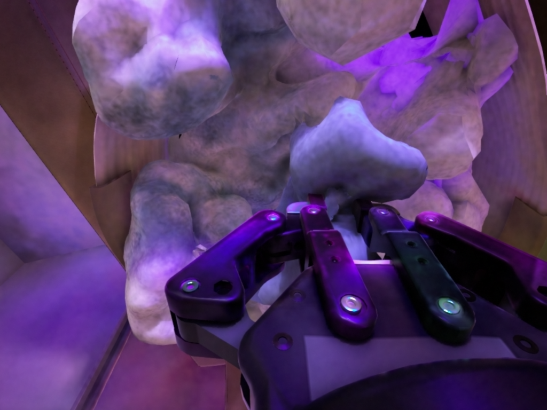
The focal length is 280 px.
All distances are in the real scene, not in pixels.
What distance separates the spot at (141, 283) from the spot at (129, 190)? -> 88 millimetres.
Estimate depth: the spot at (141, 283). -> 237 millimetres.
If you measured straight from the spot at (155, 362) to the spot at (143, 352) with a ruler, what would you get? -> 55 millimetres.
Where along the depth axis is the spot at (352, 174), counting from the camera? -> 131 millimetres.
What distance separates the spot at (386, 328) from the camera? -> 75 millimetres.
